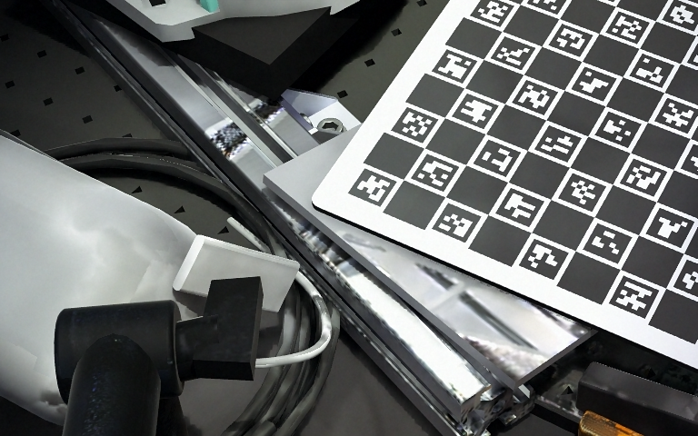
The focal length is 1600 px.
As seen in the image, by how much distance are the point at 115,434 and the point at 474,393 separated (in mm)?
260

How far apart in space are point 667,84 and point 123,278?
268mm

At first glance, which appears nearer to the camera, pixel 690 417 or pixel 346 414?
pixel 690 417

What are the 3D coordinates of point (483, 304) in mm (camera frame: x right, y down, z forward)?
(55, 35, 645)

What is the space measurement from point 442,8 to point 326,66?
2.80 inches

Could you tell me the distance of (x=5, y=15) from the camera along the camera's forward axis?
844mm

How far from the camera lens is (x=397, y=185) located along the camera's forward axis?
26.79 inches

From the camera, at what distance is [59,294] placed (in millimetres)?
606

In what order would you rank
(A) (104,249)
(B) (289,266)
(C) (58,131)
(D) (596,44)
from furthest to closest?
(C) (58,131), (D) (596,44), (B) (289,266), (A) (104,249)

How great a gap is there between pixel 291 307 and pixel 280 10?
14.1 centimetres

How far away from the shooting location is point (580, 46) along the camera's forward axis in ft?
2.40

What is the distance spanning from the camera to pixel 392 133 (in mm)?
698

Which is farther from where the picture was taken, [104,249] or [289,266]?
[289,266]

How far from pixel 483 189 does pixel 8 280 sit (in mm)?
202

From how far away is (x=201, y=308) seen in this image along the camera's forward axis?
635 millimetres

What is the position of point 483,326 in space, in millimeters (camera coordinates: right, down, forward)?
(53, 43, 636)

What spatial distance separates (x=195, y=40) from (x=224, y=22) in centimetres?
1.6

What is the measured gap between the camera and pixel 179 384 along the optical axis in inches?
16.80

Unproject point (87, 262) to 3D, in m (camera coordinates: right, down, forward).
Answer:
(-0.099, 0.017, 0.606)

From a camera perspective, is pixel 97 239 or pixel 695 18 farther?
pixel 695 18

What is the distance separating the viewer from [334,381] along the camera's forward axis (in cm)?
68.9

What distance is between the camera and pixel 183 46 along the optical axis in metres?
0.75

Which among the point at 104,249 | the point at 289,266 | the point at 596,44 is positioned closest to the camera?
the point at 104,249
